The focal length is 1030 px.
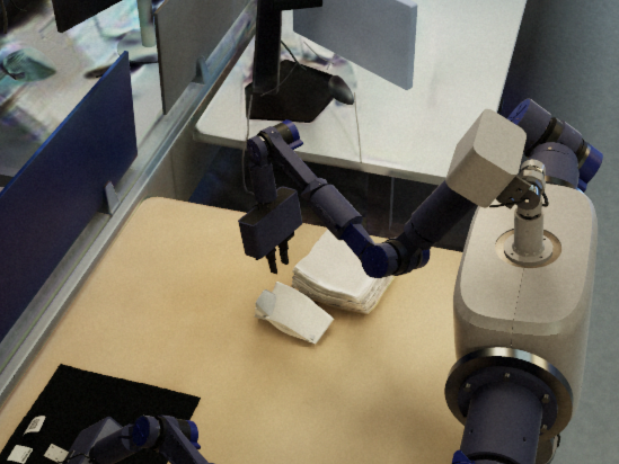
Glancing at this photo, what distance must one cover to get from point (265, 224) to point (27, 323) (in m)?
0.536

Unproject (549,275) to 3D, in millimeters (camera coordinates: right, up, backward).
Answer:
(323, -58, -1377)

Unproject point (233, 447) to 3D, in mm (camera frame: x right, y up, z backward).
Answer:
(-143, -411, -1981)

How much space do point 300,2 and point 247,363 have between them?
40.00 inches

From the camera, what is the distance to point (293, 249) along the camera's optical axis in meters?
2.422

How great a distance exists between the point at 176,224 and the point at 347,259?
457mm

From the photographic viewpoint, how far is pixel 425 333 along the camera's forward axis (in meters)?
2.206

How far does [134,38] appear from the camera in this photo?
3.238 meters

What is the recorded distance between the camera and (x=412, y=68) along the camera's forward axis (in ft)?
8.407

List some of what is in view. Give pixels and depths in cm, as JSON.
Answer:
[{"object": "folded white towel", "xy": [295, 309], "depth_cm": 220.4}]

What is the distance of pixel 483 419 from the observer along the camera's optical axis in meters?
1.271

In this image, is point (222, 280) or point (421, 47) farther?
point (421, 47)

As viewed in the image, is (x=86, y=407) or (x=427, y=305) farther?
(x=427, y=305)

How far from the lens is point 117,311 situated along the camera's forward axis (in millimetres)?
2270

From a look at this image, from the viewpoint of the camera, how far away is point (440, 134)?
2700 millimetres

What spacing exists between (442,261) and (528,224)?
1.008m

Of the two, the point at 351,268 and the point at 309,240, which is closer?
the point at 351,268

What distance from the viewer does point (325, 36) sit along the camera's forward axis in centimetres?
273.8
